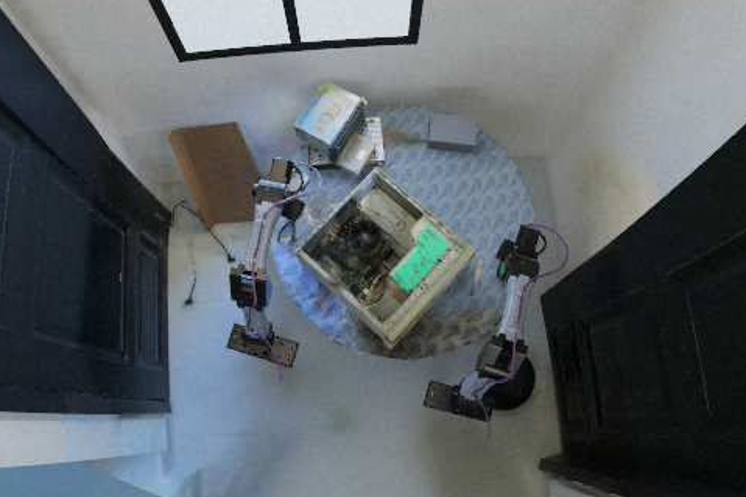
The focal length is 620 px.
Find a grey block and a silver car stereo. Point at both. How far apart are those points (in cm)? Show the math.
Grey block: at (452, 139), depth ≈ 194.8 cm
Silver car stereo: at (332, 128), depth ≈ 190.5 cm
Gap across the image ≈ 39.0 cm
Depth gap = 194.8 − 190.5 = 4.3 cm
Straight-line distance = √(gap across the image² + depth gap²) = √(39.0² + 4.3²) = 39.2 cm
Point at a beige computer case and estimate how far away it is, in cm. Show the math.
Pixel: (444, 253)
Edge pixels: (336, 207), (434, 300)
Apparent span = √((434 − 336)² + (300 − 207)²) = 135 px
Physical span ≈ 39.2 cm
Depth = focal length × physical span ÷ apparent span = 620 × 39.2 ÷ 135 = 180.0 cm
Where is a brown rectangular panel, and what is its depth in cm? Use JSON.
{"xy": [211, 167], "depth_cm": 241.7}
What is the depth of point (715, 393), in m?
1.082
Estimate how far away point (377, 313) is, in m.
1.850
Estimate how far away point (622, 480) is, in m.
1.451
